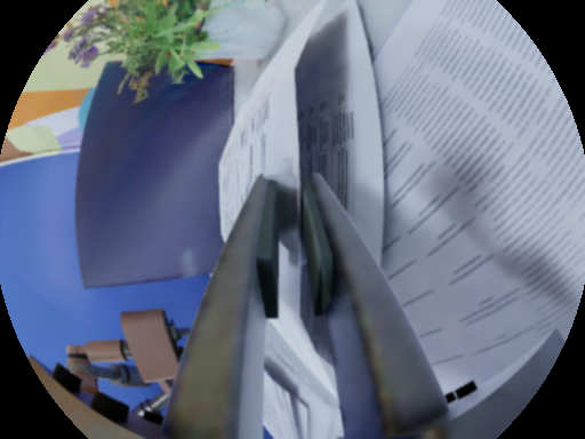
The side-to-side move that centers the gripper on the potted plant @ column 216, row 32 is 0.07 metres left.
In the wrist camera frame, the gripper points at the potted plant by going up.
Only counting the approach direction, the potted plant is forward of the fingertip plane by 0.15 metres.
